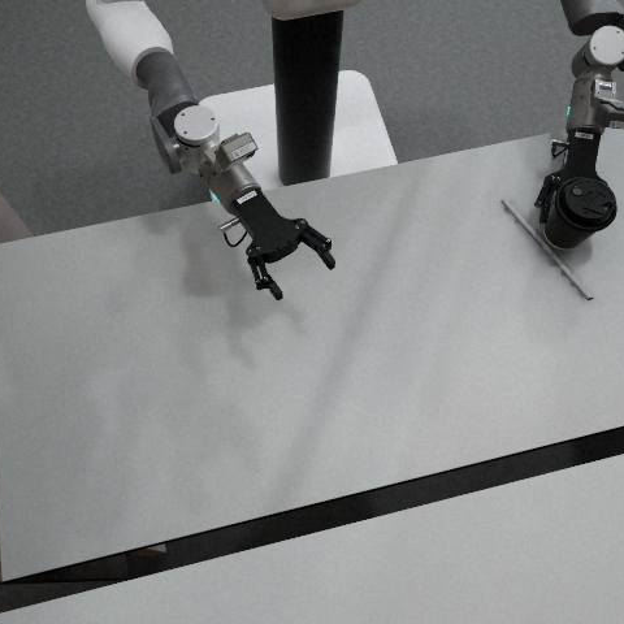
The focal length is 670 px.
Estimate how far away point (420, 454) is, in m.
0.935
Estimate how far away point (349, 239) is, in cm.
105.8
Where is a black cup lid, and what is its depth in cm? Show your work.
Pixel: (580, 217)
Edges: (555, 197), (615, 212)
Size in pixels = sqrt((615 - 555)^2 + (212 - 197)^2) = 62 px
True size: about 8.9 cm
Distance from the camera = focal length * true size / size in pixels = 670 * 8.9 / 62 = 96.2 cm
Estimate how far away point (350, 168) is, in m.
1.664
